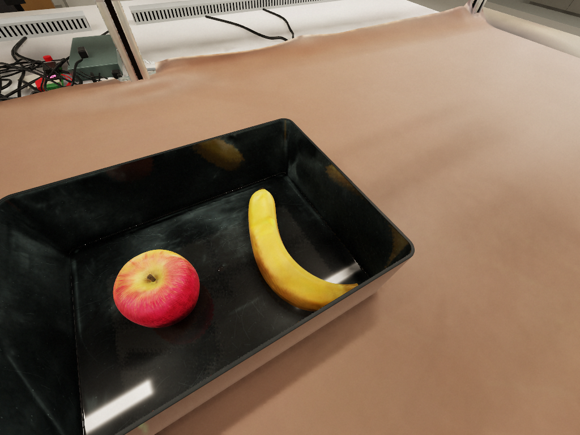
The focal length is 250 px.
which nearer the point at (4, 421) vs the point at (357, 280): the point at (4, 421)
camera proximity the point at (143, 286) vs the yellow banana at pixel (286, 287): the point at (143, 286)
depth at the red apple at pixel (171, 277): 225 millimetres
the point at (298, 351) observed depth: 255 millimetres
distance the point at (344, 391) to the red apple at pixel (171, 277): 194 millimetres
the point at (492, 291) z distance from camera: 302 millimetres
